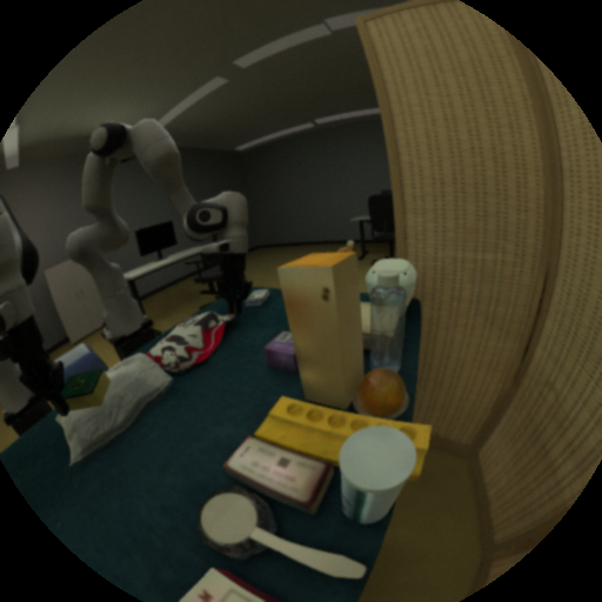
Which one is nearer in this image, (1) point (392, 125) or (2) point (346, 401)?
(2) point (346, 401)

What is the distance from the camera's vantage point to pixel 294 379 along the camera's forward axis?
1.336 ft

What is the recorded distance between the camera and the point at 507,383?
1.715 feet

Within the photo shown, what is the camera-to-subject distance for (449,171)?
0.463 m

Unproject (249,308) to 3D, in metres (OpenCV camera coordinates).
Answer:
(-0.164, 0.025, 0.740)

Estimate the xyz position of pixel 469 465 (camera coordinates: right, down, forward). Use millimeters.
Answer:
(747, 727, 663)

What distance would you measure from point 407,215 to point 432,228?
8.2 centimetres

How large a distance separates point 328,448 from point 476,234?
1.995ft

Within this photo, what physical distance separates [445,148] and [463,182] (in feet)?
0.340

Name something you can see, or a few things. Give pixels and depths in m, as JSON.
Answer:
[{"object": "beige carton", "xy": [334, 285], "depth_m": 0.250}, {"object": "clear plastic bottle", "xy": [382, 346], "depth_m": 0.345}, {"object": "white handled utensil", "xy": [233, 524], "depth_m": 0.150}, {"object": "white plastic bag", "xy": [114, 415], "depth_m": 0.292}]

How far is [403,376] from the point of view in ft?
1.194

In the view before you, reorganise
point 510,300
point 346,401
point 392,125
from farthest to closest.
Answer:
1. point 392,125
2. point 510,300
3. point 346,401

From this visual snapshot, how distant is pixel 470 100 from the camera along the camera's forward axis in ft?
1.057

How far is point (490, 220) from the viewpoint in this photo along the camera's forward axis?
1.442 ft

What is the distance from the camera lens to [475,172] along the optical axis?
416mm

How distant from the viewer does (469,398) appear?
643 mm

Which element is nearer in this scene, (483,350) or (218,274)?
(483,350)

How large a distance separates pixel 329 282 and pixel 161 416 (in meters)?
0.371
